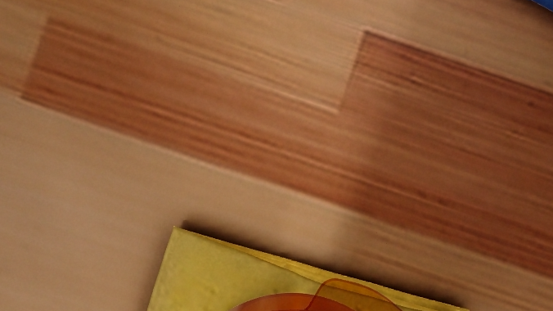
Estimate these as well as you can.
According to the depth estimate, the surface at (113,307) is 0.194 metres from the camera.
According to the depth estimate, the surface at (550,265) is 0.192 metres from the camera.
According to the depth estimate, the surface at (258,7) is 0.193 metres from the camera.
